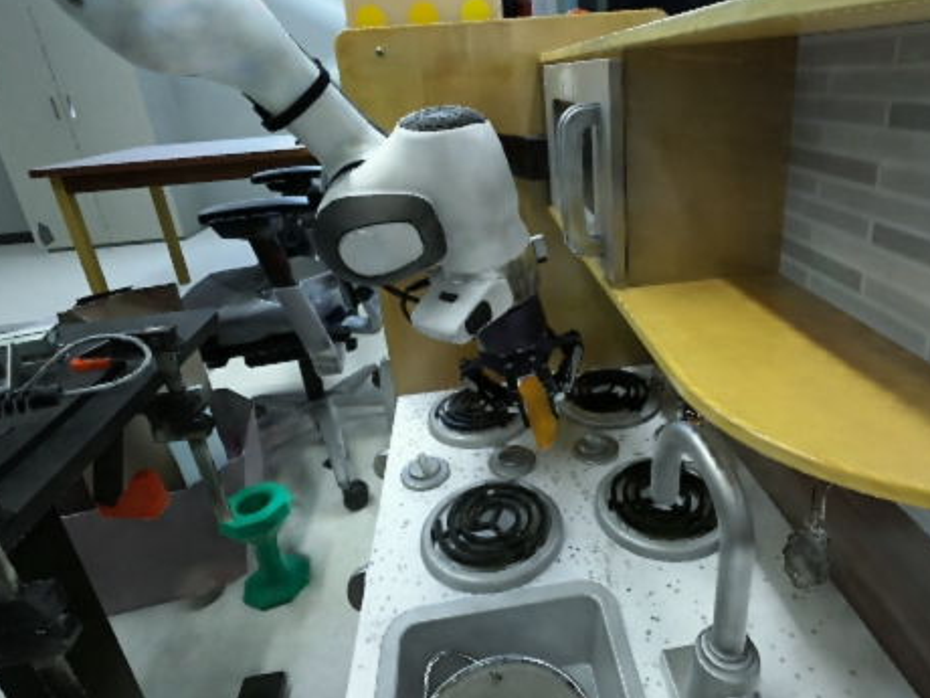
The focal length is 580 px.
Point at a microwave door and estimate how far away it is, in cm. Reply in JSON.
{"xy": [589, 177], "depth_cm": 51.8}
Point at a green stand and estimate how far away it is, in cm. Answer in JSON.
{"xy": [263, 512], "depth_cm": 111.6}
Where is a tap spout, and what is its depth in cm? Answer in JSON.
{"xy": [742, 539], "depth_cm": 31.1}
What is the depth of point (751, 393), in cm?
28.9
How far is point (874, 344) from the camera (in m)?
0.328
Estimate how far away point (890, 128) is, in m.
0.315
